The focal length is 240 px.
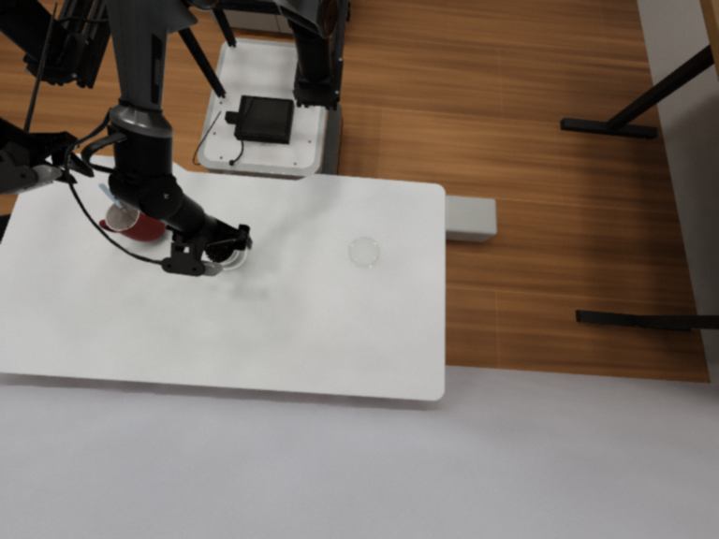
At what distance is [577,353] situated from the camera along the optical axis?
1.374 m

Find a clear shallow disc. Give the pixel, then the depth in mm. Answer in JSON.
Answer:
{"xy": [367, 257], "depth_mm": 661}

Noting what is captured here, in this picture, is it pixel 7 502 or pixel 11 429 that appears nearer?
pixel 7 502

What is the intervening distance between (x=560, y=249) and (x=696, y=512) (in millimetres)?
1465

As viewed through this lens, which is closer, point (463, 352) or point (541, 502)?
point (541, 502)

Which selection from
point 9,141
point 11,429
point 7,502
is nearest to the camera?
point 7,502

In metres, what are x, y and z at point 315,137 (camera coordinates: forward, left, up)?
(1.014, 0.188, 0.561)

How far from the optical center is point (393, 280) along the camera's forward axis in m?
0.655

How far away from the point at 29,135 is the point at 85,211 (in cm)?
16.5

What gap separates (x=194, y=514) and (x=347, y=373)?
36.8 cm

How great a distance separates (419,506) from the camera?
311 millimetres

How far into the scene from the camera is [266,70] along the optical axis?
1.068 meters

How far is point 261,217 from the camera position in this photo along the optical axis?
676mm

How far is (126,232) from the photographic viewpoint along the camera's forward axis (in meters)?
0.575

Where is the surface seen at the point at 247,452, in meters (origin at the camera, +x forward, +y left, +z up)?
(0.401, 0.187, -0.306)

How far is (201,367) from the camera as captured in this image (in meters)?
0.598

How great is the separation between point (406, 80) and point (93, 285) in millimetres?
2016

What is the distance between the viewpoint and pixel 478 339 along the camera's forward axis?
136.9 cm
